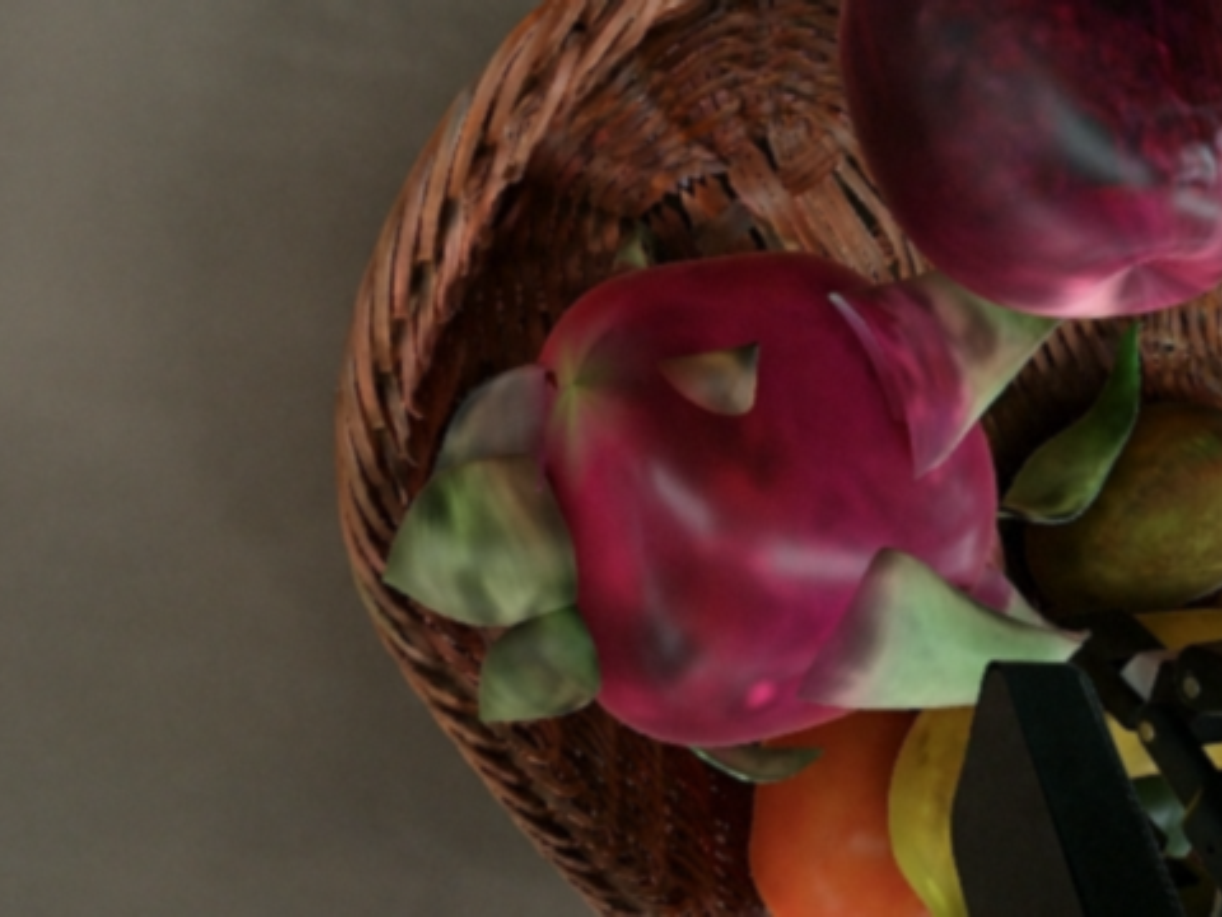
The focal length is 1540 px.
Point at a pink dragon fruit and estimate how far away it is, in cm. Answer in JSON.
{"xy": [645, 513], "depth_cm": 27.2}
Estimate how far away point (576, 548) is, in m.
0.286
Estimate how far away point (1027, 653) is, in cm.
28.3
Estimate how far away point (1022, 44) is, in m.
0.256
